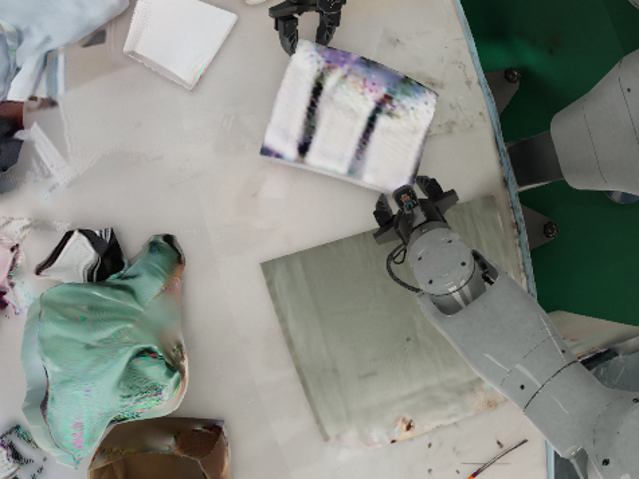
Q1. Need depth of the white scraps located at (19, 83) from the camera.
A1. 76.2 centimeters

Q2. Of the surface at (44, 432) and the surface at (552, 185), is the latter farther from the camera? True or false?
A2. true

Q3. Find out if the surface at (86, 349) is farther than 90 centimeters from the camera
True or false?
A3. false

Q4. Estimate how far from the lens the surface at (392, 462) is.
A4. 78.8 centimeters

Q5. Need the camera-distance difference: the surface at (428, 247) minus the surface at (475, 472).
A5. -26.3 centimeters

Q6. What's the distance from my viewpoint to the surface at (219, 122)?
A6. 76.7 centimeters

